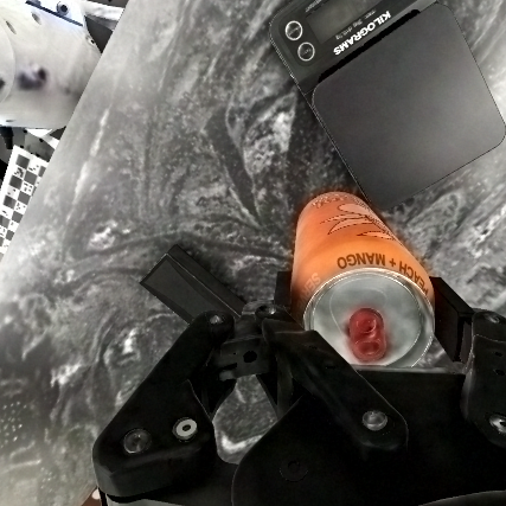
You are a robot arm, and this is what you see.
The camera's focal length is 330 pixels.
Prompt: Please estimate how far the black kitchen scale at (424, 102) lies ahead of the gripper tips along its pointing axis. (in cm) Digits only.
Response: 14.1

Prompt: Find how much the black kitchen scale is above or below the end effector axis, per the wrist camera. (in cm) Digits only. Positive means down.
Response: -10.2

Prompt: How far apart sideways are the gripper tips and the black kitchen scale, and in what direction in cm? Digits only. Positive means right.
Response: +7.4

